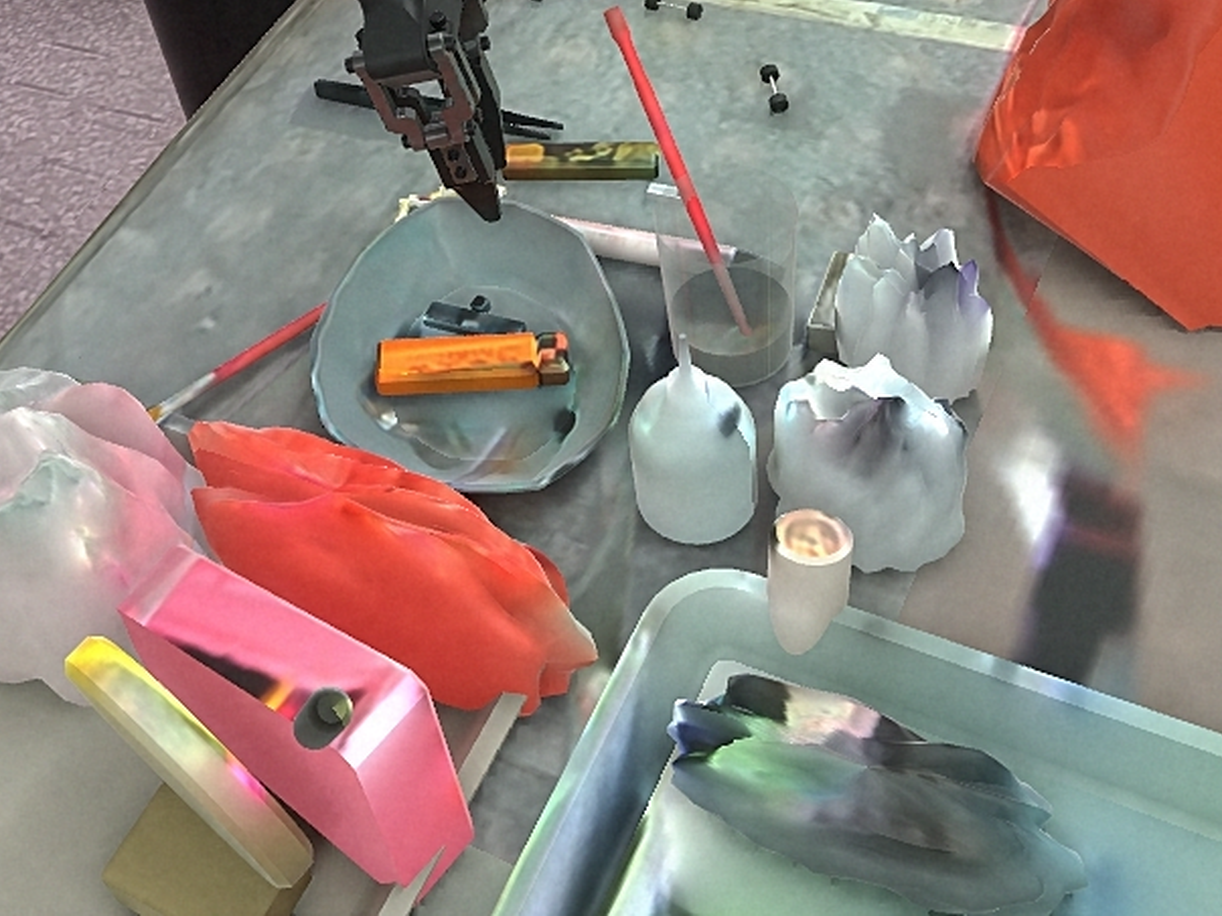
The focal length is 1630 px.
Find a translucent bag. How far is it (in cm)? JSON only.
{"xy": [71, 467], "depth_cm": 56.5}
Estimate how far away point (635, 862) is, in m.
0.545
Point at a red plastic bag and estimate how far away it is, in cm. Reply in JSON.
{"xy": [1146, 82], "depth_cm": 67.8}
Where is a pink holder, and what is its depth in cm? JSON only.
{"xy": [367, 781], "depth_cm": 48.3}
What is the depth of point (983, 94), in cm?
77.0
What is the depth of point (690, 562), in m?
0.624
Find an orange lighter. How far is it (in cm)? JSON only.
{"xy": [529, 361], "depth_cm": 68.9}
